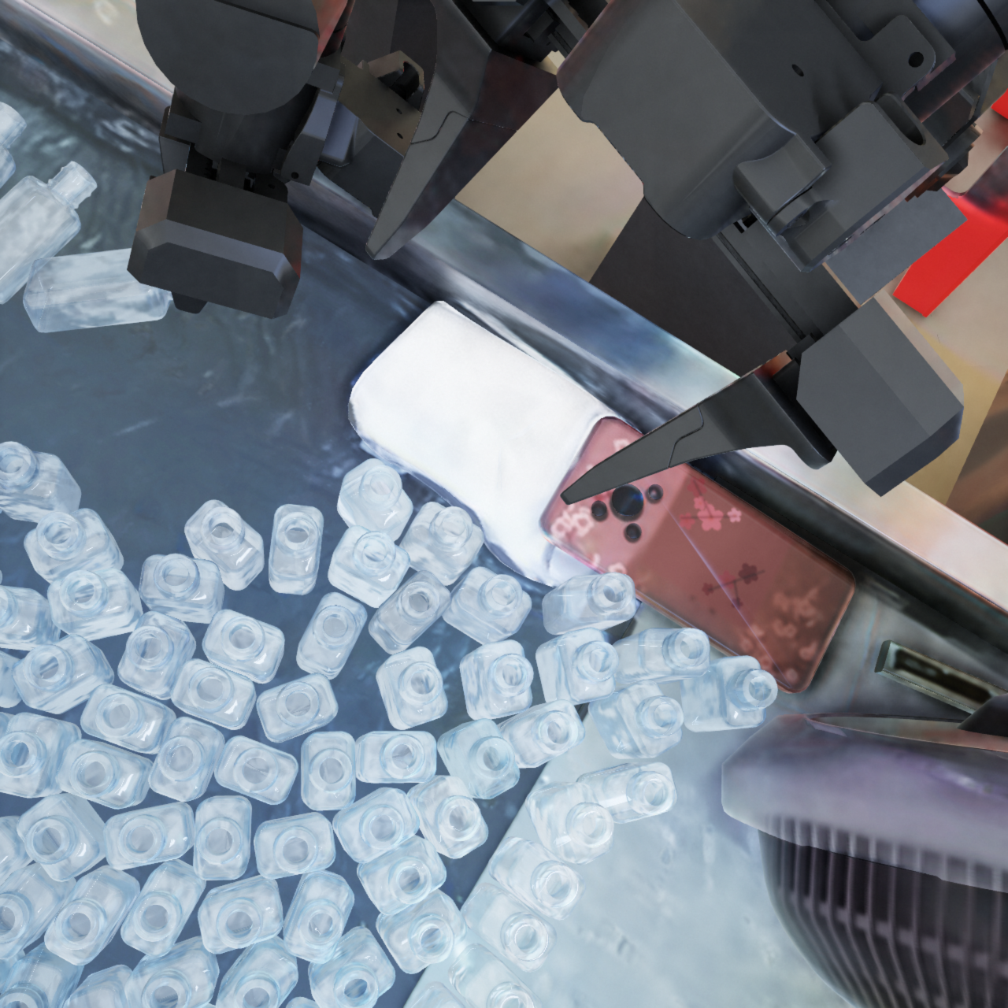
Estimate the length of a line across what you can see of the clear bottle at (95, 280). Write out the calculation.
Actual span ≈ 3.6 cm
Edge pixels: (92, 252), (100, 326)
Apparent span = √((100 − 92)² + (326 − 252)²) = 74 px
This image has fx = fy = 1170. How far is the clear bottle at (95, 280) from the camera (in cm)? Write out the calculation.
Depth = focal length × actual span ÷ apparent span = 1170 × 3.6 ÷ 74 = 56.9 cm
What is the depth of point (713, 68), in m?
0.218
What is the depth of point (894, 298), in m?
1.544
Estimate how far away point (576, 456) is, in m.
0.629
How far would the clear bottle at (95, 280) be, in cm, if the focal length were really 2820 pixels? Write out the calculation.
Depth = focal length × actual span ÷ apparent span = 2820 × 3.6 ÷ 74 = 137.2 cm
